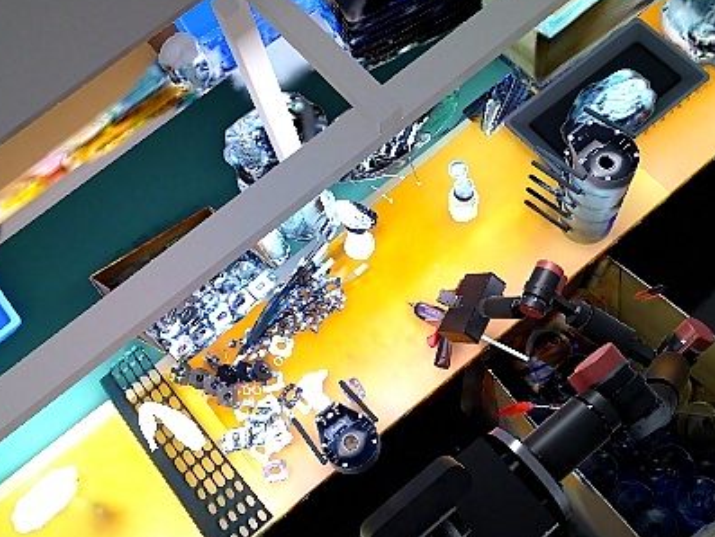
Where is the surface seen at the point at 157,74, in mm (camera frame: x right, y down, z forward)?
(-503, -488, 2182)

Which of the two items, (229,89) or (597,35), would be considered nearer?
(597,35)

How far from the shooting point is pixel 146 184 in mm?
2150

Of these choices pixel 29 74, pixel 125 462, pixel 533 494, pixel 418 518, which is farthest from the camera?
pixel 125 462

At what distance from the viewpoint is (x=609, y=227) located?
6.312 ft

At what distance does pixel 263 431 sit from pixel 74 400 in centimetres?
45.7

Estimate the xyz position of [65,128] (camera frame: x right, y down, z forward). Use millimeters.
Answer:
(-726, -347, 2147)

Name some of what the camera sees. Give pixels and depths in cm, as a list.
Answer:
- round housing [337, 433]: 183.0 cm
- black slotted tray [190, 498]: 182.4 cm

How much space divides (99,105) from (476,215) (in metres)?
0.971

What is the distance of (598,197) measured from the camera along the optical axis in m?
1.753

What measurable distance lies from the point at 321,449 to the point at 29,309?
0.786 meters

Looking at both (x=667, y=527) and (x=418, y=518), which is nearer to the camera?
(x=418, y=518)

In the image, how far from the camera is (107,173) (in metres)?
2.172

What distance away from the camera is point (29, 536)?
5.993ft

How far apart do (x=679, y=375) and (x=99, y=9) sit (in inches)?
42.65

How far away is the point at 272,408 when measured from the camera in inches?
73.08

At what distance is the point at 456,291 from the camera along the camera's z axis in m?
1.833

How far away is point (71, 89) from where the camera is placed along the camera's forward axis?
1185 mm
